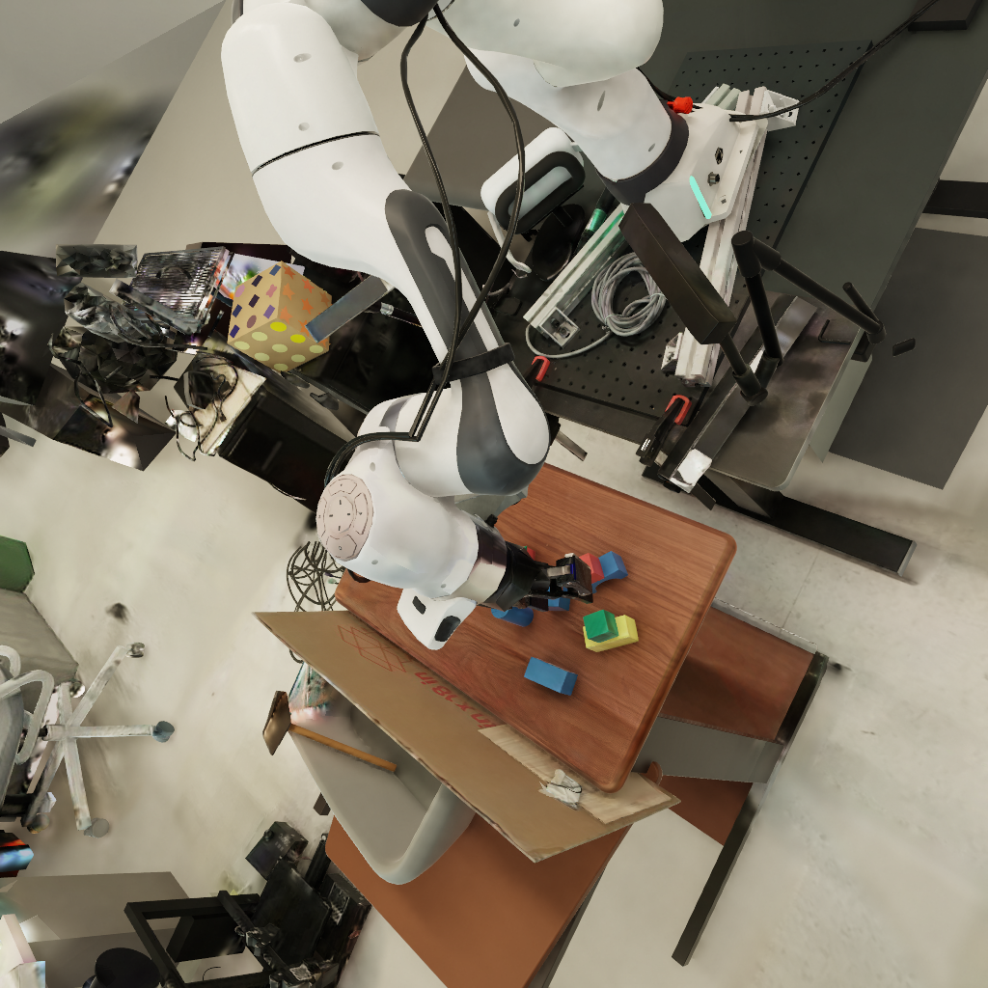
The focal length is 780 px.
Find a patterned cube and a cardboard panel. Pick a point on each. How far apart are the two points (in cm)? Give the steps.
Patterned cube: pixel (281, 303), depth ~ 200.1 cm
Cardboard panel: pixel (441, 738), depth ~ 98.7 cm
Difference across the image ~ 92.6 cm
Depth difference = 200.1 - 98.7 = 101.4 cm
Straight-line distance = sqrt(difference across the image**2 + depth difference**2) = sqrt(92.6**2 + 101.4**2) = 137.3 cm
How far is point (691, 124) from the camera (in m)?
1.051
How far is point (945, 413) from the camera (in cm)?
157.0
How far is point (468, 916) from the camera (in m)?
1.144
